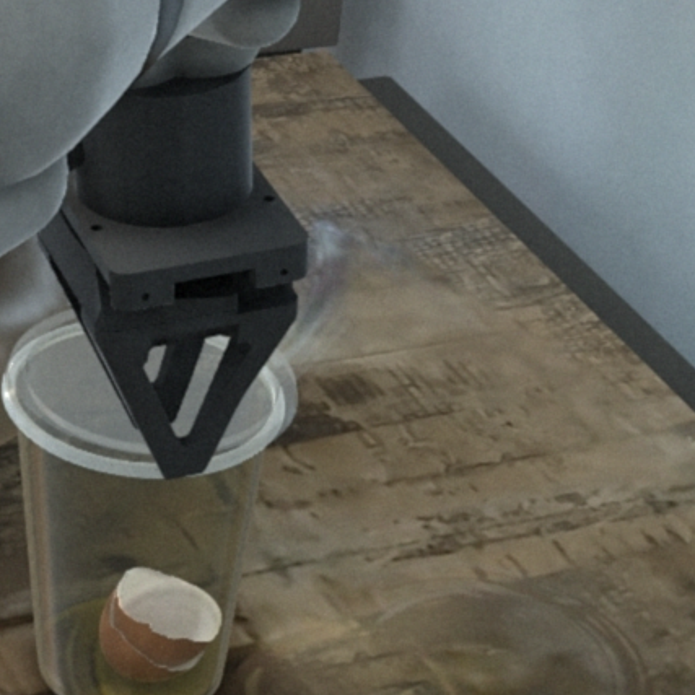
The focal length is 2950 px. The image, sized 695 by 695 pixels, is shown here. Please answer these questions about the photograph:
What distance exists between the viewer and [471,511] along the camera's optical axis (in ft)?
4.36

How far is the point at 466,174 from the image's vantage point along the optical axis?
162.8 centimetres

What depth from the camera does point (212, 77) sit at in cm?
91.0

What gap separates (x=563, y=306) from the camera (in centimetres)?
149.8

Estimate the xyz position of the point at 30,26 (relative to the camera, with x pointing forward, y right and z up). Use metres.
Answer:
(0.581, -0.063, 0.063)

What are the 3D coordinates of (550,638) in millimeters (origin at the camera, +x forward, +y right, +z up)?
(1255, 87, -124)

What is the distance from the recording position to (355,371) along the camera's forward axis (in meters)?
1.42

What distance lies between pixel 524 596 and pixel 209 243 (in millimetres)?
410

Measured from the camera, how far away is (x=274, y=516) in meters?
1.31

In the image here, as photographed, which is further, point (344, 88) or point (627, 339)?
point (344, 88)

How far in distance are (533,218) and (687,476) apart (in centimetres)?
25.9

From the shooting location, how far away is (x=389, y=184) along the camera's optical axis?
1.59 meters

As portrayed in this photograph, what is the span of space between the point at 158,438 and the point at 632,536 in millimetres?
413

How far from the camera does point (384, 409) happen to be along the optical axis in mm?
1395

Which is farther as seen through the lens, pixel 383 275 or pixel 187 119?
pixel 383 275

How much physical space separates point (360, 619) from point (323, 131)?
1.475 ft
